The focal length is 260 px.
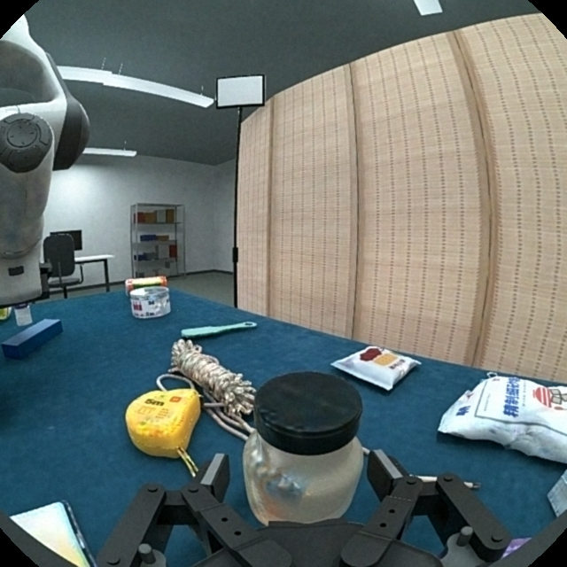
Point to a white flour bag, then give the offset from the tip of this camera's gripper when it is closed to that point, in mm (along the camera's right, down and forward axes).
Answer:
[504, 421], offset (196, 16, 19)

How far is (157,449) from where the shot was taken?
0.560 ft

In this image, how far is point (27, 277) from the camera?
0.195m

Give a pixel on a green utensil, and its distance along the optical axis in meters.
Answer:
(190, 337), 0.438 meters

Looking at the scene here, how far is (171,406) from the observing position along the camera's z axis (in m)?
0.207

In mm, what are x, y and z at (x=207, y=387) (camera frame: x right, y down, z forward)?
(-87, 119, 271)

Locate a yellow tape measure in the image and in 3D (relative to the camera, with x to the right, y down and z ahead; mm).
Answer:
[158,412], at (-114, 117, 195)

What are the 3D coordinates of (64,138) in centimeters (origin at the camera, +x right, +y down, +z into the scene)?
(-26.6, -17.6, 19.6)

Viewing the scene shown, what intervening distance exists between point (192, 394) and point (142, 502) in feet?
0.550

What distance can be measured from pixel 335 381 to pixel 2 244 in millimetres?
353

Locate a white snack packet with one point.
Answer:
[379,374]

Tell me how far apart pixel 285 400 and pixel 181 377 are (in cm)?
23.0

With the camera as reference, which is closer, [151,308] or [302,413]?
[302,413]

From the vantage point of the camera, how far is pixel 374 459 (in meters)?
0.119

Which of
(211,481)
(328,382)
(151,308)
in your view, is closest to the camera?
(211,481)

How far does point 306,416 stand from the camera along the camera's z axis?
12.1cm

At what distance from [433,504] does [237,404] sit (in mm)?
212

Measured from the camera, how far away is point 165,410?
0.199 meters

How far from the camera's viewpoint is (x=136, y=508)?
0.063 m

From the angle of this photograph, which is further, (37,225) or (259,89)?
(259,89)

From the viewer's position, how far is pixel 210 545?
0.199 feet

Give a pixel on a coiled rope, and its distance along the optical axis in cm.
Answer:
[222, 379], 26.0 cm
